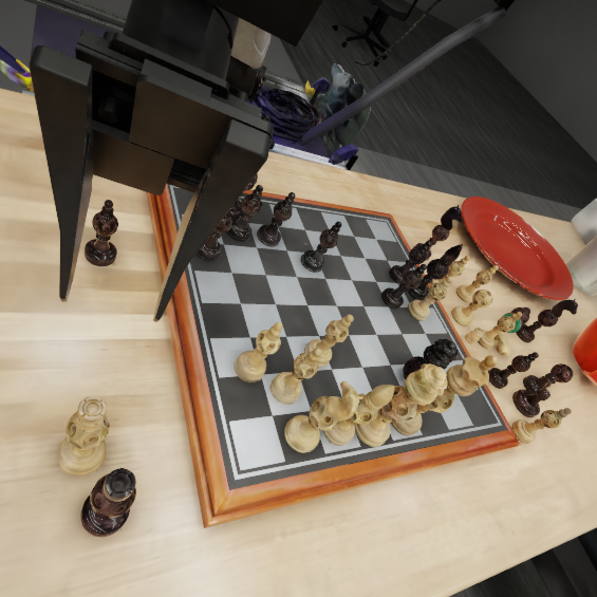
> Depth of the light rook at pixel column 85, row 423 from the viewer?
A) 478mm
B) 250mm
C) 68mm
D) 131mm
B
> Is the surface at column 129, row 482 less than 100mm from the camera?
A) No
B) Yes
A
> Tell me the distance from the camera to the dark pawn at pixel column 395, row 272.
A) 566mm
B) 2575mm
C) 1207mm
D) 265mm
A
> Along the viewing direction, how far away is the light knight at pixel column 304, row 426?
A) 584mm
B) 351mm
B
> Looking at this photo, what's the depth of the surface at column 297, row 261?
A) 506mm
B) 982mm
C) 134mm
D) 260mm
A
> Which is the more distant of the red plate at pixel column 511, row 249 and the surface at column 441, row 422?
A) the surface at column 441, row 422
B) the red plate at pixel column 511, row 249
B
